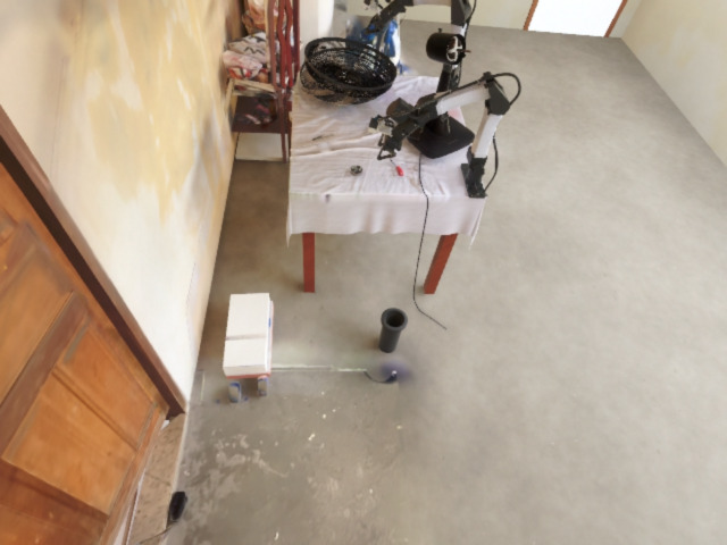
The width of the white box is about nineteen centimetres.
The longest side of the white box is approximately thirty-nine centimetres.
Comparing the pale pink bag located at (228, 59) and the white box, the more distant object is the pale pink bag.
The z-distance from the camera to the dark grey cylinder is two hundred thirteen centimetres.
